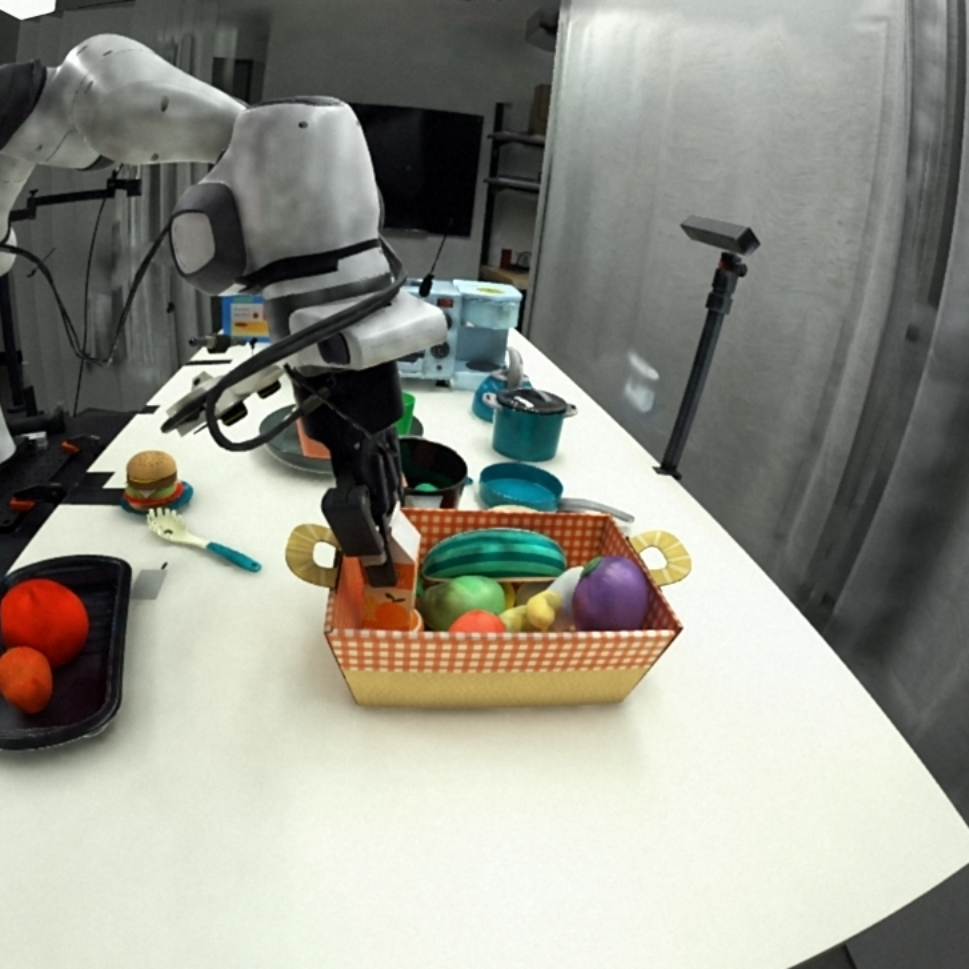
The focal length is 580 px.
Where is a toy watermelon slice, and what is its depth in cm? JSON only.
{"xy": [524, 561], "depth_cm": 49.9}
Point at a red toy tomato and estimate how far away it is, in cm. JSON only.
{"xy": [45, 627], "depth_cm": 38.9}
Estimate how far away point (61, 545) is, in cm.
57.8
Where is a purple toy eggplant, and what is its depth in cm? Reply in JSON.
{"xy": [601, 601], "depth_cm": 42.1}
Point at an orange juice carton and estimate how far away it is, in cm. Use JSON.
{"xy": [389, 612], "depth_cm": 46.5}
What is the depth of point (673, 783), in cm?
39.2
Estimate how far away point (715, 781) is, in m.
0.392
